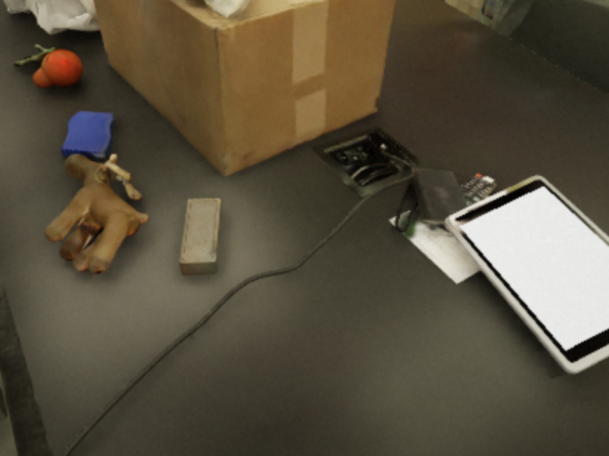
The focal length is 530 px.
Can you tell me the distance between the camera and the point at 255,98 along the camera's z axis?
83.5 cm

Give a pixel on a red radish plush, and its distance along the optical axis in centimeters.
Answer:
[55, 73], 102.6 centimeters

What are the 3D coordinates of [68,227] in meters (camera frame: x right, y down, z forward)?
(-0.336, -0.001, 0.761)

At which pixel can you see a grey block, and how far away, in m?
(209, 230), 0.776 m

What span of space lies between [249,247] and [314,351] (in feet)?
0.653

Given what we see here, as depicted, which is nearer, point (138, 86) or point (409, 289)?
point (409, 289)

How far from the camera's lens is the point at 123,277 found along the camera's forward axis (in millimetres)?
746

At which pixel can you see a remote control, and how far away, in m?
(480,182), 0.897 m

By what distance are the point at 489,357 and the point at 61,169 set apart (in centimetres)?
73.5

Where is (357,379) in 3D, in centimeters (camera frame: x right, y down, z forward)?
(6.6, 18.7, 65.1)

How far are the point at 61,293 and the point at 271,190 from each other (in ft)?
1.163

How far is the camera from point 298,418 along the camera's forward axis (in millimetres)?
614

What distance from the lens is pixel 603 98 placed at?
1.143 meters

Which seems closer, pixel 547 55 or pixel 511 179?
pixel 511 179

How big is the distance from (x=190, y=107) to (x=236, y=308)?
370 mm

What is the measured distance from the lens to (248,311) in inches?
28.13

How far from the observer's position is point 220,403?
0.623 meters

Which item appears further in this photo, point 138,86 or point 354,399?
point 138,86

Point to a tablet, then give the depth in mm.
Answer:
[528, 237], 742 mm

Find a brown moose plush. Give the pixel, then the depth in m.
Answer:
(100,213), 0.766 m

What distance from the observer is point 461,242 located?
763mm

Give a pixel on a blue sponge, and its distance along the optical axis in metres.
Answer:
(82, 131), 0.944 metres

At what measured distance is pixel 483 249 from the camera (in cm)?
74.5
